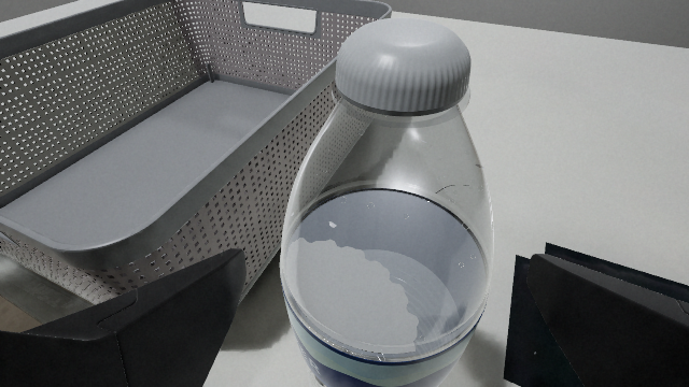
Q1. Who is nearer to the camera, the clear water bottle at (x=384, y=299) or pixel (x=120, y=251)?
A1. clear water bottle at (x=384, y=299)

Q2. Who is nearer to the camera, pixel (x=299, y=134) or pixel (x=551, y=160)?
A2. pixel (x=299, y=134)

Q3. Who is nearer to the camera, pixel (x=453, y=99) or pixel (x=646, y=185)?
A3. pixel (x=453, y=99)

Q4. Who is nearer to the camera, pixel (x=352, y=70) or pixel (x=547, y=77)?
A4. pixel (x=352, y=70)

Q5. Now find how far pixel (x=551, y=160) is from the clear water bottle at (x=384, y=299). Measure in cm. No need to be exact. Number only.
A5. 36

